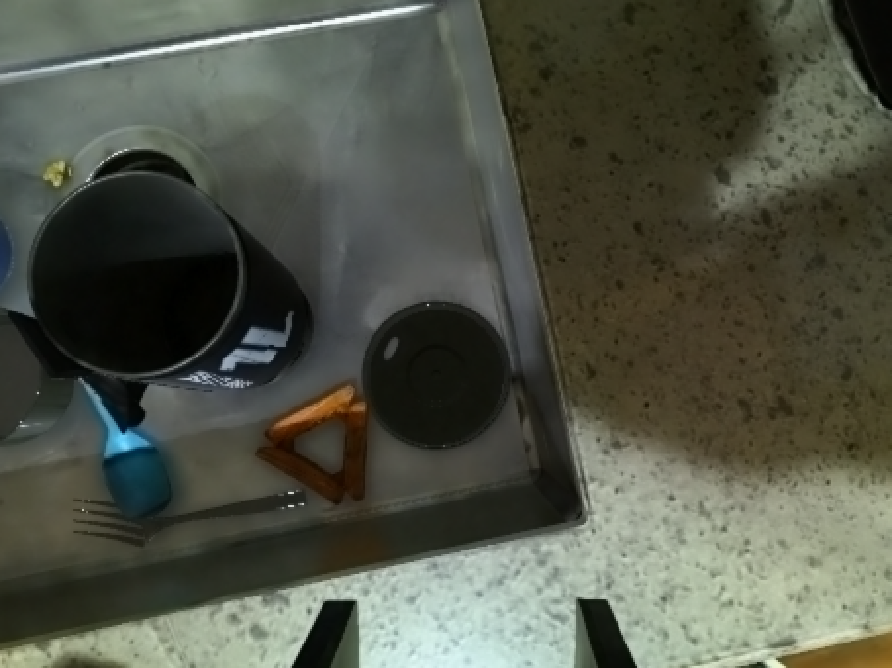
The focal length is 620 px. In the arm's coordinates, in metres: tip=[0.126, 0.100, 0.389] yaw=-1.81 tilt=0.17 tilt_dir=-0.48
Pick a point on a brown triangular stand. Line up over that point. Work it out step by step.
Brown triangular stand: pixel (347, 410)
Going straight down, the gripper lands at: (459, 478)
Gap right in the picture ≈ -0.083 m
Gap up in the picture ≈ 0.052 m
Picture right, in the arm's axes = (cos(yaw), sin(yaw)) = (cos(-1.81), sin(-1.81)) = (-0.237, -0.972)
Picture up, in the arm's axes = (-sin(yaw), cos(yaw)) = (0.972, -0.237)
Move = gap right × picture right + gap up × picture up = -0.083 × (-0.237, -0.972) + 0.052 × (0.972, -0.237) = (0.070, 0.068) m
Goal = tip + move = (0.126, 0.100) + (0.070, 0.068) = (0.196, 0.168) m
Distance to move = √(0.070² + 0.068²) = 0.098 m
Already lined up (within 0.02 m)? 0.098 ≥ 0.02, so no
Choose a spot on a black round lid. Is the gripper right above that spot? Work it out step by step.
Black round lid: pixel (471, 371)
Going straight down, the gripper lands at: (459, 478)
Gap right in the picture ≈ 0.009 m
Gap up in the picture ≈ 0.081 m
Picture right, in the arm's axes = (cos(yaw), sin(yaw)) = (cos(-1.81), sin(-1.81)) = (-0.237, -0.972)
Picture up, in the arm's axes = (-sin(yaw), cos(yaw)) = (0.972, -0.237)
Move = gap right × picture right + gap up × picture up = 0.009 × (-0.237, -0.972) + 0.081 × (0.972, -0.237) = (0.077, -0.028) m
Goal = tip + move = (0.126, 0.100) + (0.077, -0.028) = (0.203, 0.072) m
Distance to move = √(0.077² + (-0.028)²) = 0.082 m
Lined up (within 0.02 m)? 0.082 ≥ 0.02, so no
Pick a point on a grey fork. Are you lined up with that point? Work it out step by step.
Grey fork: pixel (247, 506)
Going straight down, the gripper lands at: (459, 478)
Gap right in the picture ≈ -0.156 m
Gap up in the picture ≈ -0.019 m
Picture right, in the arm's axes = (cos(yaw), sin(yaw)) = (cos(-1.81), sin(-1.81)) = (-0.237, -0.972)
Picture up, in the arm's axes = (-sin(yaw), cos(yaw)) = (0.972, -0.237)
Move = gap right × picture right + gap up × picture up = -0.156 × (-0.237, -0.972) + (-0.019) × (0.972, -0.237) = (0.019, 0.156) m
Goal = tip + move = (0.126, 0.100) + (0.019, 0.156) = (0.145, 0.256) m
Distance to move = √(0.019² + 0.156²) = 0.157 m
Lined up (within 0.02 m)? 0.157 ≥ 0.02, so no
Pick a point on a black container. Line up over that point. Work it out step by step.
Black container: pixel (165, 283)
Going straight down, the gripper lands at: (459, 478)
Gap right in the picture ≈ -0.202 m
Gap up in the picture ≈ 0.139 m
Picture right, in the arm's axes = (cos(yaw), sin(yaw)) = (cos(-1.81), sin(-1.81)) = (-0.237, -0.972)
Picture up, in the arm's axes = (-sin(yaw), cos(yaw)) = (0.972, -0.237)
Move = gap right × picture right + gap up × picture up = -0.202 × (-0.237, -0.972) + 0.139 × (0.972, -0.237) = (0.183, 0.163) m
Goal = tip + move = (0.126, 0.100) + (0.183, 0.163) = (0.309, 0.263) m
Distance to move = √(0.183² + 0.163²) = 0.245 m
Already lined up (within 0.02 m)? 0.245 ≥ 0.02, so no
